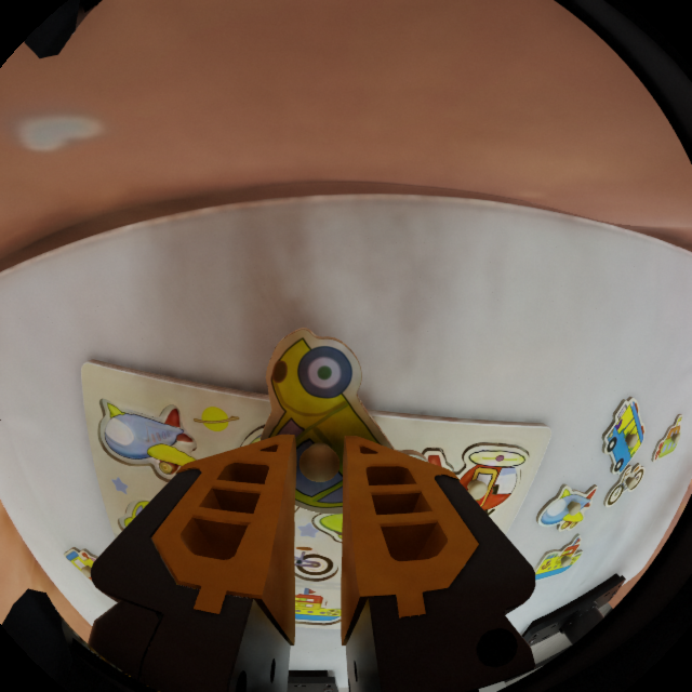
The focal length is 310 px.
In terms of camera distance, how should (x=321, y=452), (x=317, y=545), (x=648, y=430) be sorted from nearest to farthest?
(x=321, y=452), (x=317, y=545), (x=648, y=430)

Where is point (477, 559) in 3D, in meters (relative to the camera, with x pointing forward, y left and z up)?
(0.036, -0.020, -0.033)

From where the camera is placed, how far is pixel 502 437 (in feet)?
0.525

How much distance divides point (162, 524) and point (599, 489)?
12.74 inches

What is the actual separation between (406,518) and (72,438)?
22.7cm

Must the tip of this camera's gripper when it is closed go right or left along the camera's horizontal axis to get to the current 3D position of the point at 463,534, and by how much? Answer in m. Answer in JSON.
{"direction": "right", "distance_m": 0.028}

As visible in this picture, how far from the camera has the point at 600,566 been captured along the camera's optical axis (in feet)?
0.759

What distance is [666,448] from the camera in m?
0.195

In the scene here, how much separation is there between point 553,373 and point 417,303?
0.341 ft

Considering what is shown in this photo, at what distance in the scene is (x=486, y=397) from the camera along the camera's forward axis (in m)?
0.161

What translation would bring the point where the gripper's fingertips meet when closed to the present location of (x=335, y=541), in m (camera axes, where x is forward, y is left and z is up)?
(0.073, -0.002, -0.092)

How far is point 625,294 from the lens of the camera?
0.518 ft

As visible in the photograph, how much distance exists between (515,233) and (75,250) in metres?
0.257

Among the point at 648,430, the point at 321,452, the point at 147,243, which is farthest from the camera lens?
the point at 648,430

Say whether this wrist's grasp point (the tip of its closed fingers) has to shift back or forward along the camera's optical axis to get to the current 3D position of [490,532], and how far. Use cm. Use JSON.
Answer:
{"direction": "back", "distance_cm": 5.1}

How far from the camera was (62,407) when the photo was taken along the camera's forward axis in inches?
5.60

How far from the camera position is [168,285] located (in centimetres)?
13.6

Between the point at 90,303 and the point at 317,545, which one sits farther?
the point at 317,545

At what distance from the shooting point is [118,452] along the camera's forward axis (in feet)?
0.483

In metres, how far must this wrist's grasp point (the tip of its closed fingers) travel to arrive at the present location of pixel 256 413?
0.064

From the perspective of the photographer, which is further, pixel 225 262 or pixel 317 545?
pixel 317 545

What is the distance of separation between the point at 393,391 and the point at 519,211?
125 millimetres

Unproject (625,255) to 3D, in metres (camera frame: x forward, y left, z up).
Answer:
(0.152, -0.207, 0.067)

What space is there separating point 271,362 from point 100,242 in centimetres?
13.9

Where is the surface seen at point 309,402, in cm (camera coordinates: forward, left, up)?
(9.2, 1.1, -1.7)

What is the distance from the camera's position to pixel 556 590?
226mm

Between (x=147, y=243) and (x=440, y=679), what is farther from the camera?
(x=147, y=243)
